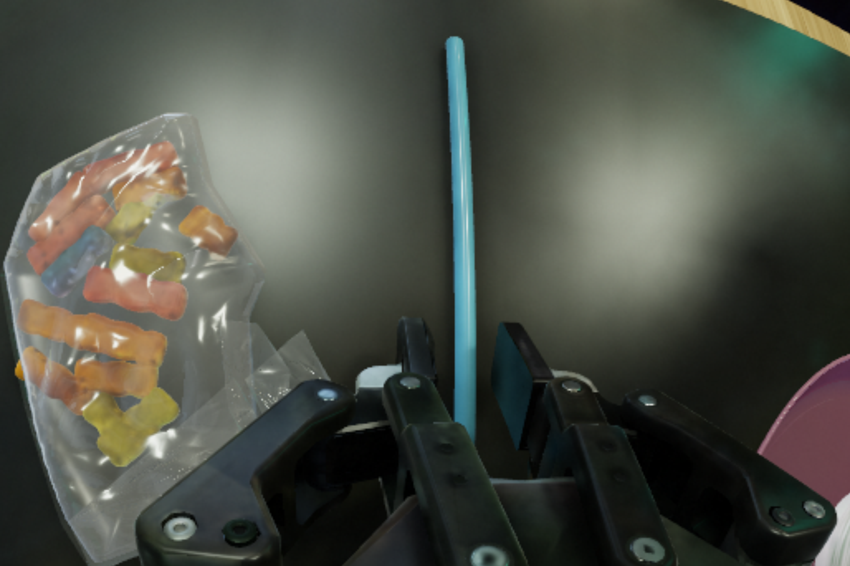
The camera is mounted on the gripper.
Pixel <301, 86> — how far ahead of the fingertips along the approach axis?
68 mm.
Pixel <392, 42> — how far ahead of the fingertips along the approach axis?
81 mm.
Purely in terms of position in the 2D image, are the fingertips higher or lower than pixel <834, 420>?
Higher.
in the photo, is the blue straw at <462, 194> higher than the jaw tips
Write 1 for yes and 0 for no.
1.
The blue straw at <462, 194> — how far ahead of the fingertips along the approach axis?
36 mm.
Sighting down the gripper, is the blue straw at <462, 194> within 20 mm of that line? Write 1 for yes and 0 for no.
0
